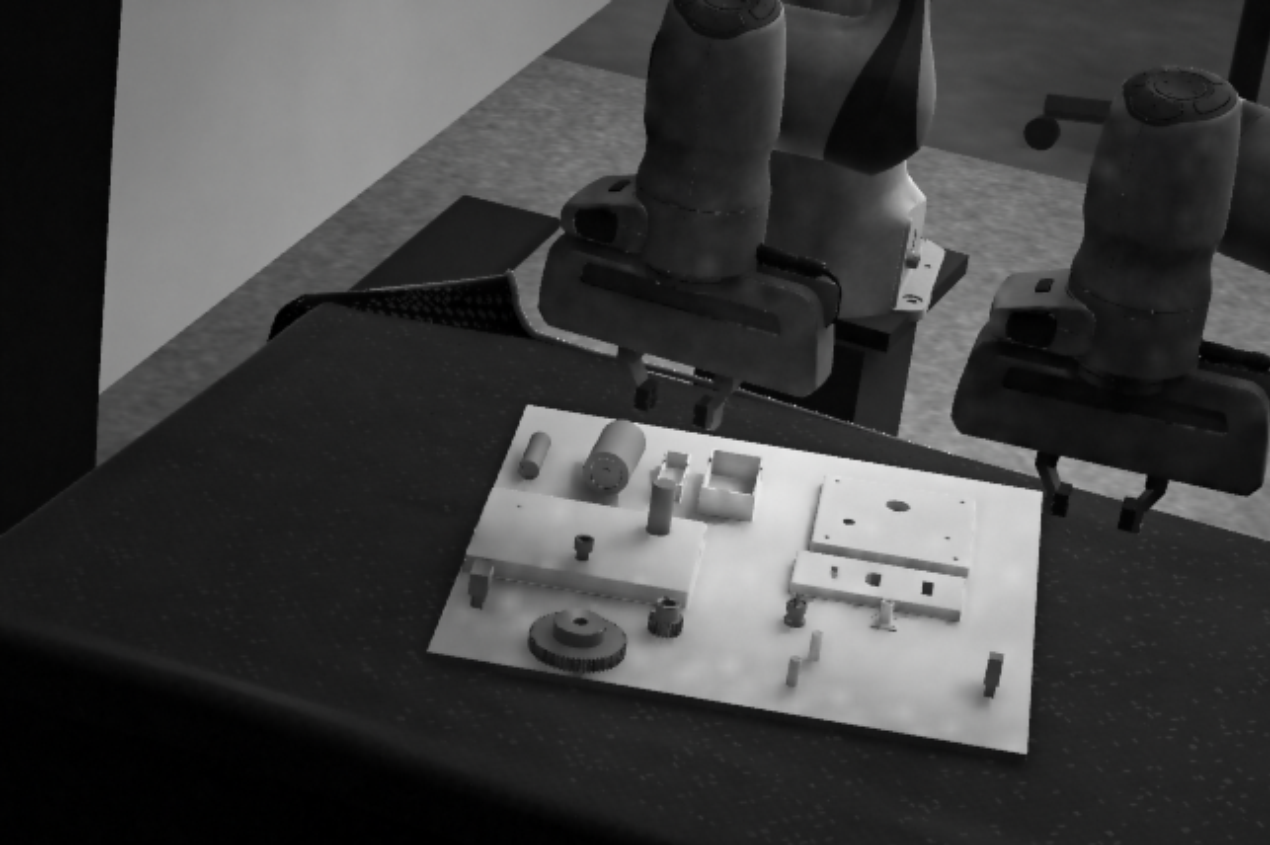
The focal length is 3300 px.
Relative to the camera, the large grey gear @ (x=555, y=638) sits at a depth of 7 ft.
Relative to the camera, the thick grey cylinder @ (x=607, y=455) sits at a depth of 8 ft.
